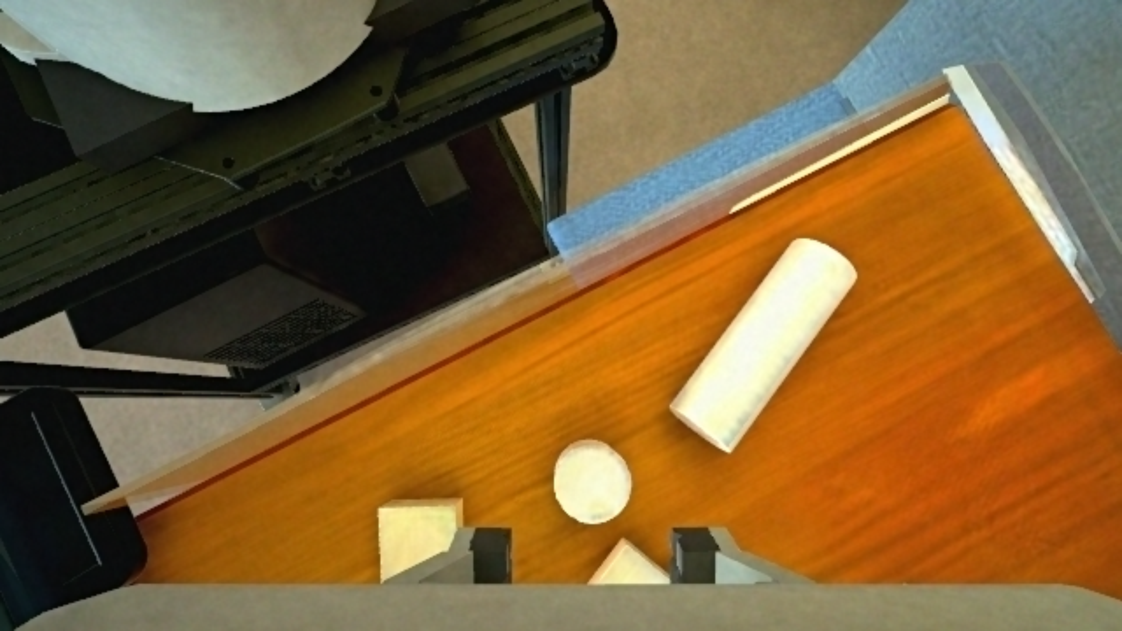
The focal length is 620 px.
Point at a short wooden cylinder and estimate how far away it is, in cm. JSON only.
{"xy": [591, 488], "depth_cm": 23.0}
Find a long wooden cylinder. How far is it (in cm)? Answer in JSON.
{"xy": [791, 300], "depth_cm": 24.1}
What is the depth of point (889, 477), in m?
0.26
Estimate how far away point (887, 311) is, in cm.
27.1
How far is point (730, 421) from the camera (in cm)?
23.5
